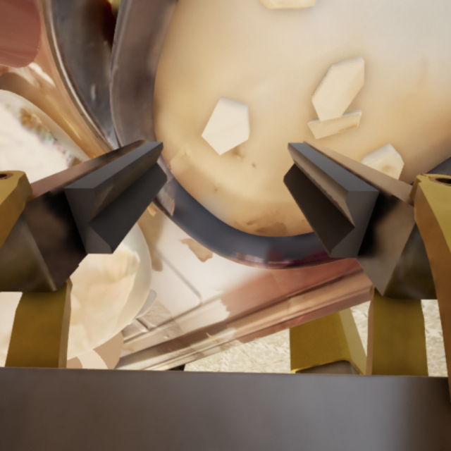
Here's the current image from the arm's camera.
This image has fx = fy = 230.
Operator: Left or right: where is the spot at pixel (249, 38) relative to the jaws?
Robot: right
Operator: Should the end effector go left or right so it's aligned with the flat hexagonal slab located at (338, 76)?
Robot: right
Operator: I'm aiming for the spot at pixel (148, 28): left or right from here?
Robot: left
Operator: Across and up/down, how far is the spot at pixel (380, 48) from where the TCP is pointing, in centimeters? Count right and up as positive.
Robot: [10.6, 5.9]
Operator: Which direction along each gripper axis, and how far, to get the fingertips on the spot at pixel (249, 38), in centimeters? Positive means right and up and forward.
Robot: [1.6, 6.8, 9.4]
